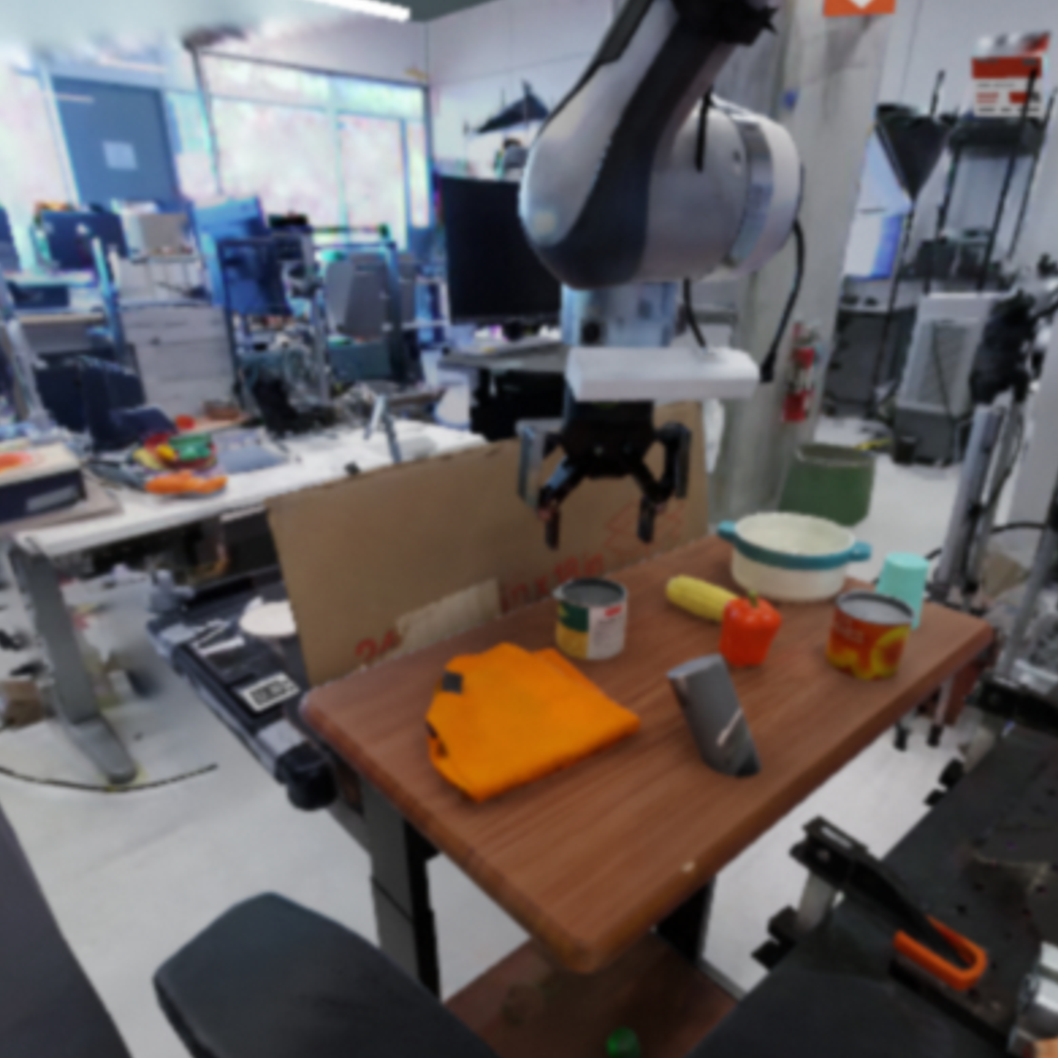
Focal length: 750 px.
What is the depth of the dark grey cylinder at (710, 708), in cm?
53.7
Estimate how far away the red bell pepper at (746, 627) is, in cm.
64.6
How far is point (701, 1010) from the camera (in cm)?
113.1
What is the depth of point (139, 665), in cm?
221.8
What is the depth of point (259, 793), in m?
1.691
